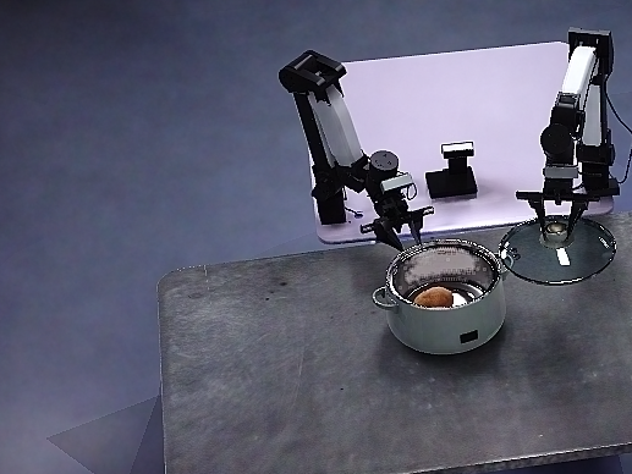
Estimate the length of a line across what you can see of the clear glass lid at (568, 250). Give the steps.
Actual size ≈ 23.6 cm
Opposite edges: (498, 250), (615, 250)
Size in the image = 615 - 498 = 117 px
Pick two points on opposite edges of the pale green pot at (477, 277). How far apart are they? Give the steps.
Actual size ≈ 26.5 cm
Opposite edges: (375, 290), (504, 302)
Size in the image = √((504 - 375)² + (302 - 290)²) = 130 px
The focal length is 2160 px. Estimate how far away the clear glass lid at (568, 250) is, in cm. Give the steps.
Distance from the camera = focal length × actual size / size in the image = 2160 × 23.6 / 117 = 435.7 cm
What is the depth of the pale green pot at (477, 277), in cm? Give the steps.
Distance from the camera = focal length × actual size / size in the image = 2160 × 26.5 / 130 = 440.3 cm
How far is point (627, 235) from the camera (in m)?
4.73
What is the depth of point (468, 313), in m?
4.36
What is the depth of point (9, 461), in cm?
540.9
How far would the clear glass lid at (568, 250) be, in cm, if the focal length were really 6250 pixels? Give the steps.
Distance from the camera = focal length × actual size / size in the image = 6250 × 23.6 / 117 = 1260.7 cm
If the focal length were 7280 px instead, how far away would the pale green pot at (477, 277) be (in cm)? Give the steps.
Distance from the camera = focal length × actual size / size in the image = 7280 × 26.5 / 130 = 1484.0 cm
